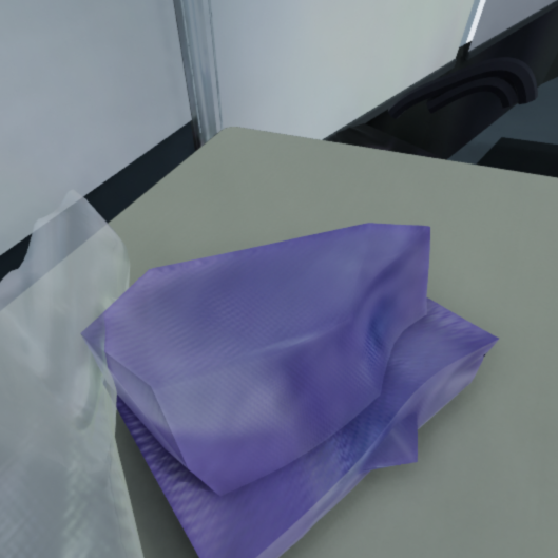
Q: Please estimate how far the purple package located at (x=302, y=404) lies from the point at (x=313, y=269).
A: 4.5cm
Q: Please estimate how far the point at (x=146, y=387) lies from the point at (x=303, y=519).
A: 5.9cm
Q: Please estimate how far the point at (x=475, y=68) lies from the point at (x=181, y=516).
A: 95.2cm
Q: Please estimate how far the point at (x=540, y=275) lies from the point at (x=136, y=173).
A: 55.6cm
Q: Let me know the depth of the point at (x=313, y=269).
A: 12.7cm
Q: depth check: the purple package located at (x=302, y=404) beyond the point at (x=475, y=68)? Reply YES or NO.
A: NO
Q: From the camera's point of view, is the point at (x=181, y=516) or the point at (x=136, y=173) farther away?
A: the point at (x=136, y=173)
